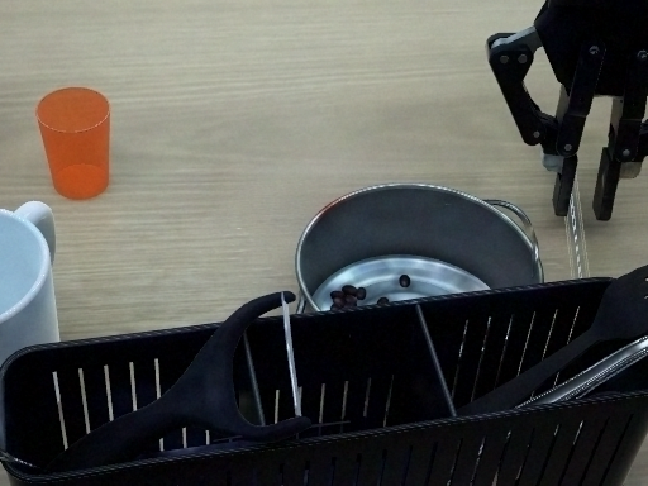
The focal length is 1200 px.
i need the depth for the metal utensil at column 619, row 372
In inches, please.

18.5

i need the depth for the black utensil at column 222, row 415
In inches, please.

17.2

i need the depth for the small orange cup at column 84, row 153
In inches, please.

25.6

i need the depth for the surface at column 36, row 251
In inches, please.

21.0

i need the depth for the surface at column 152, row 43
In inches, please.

31.1

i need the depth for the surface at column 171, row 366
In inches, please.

18.7

